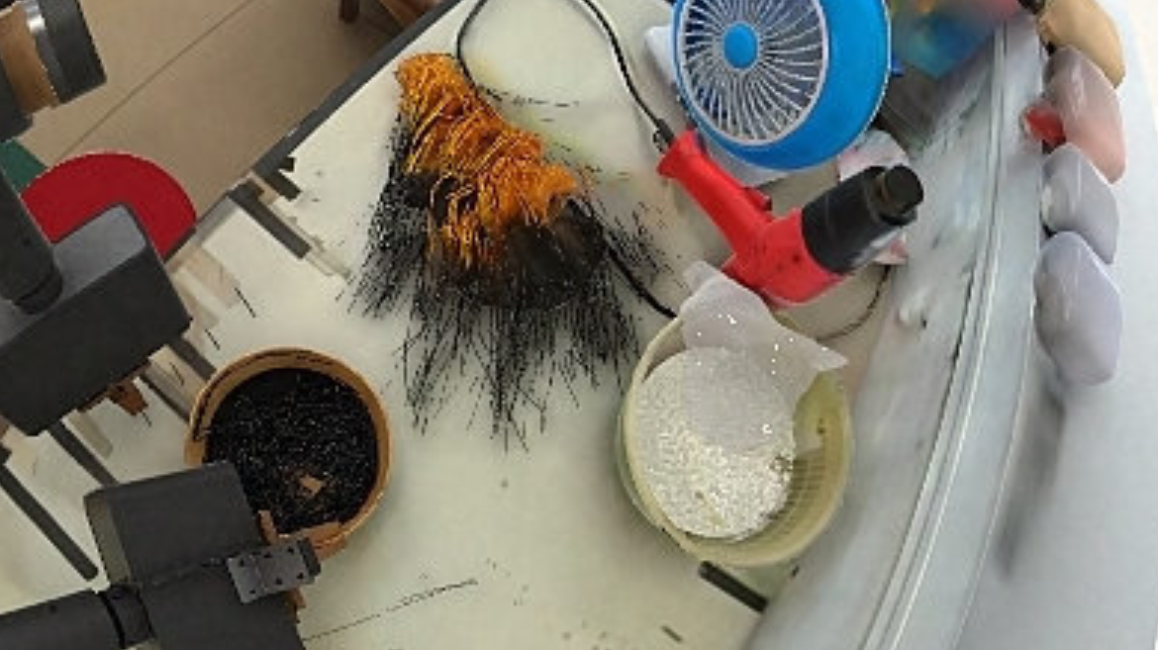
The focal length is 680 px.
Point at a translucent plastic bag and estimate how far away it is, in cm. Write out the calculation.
Position in the image: (737, 372)
Opposite edges: (688, 424), (768, 312)
Size in the image = √((768 − 688)² + (424 − 312)²) = 138 px
Actual size ≈ 10.9 cm
Distance = focal length × actual size ÷ size in the image = 680 × 10.9 ÷ 138 = 53.7 cm
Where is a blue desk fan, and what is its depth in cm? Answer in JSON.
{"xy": [844, 16], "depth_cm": 49.6}
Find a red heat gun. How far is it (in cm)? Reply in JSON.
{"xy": [803, 274], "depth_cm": 50.5}
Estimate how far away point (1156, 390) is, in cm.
46.3
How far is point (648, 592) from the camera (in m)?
0.50
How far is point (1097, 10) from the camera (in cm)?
59.3
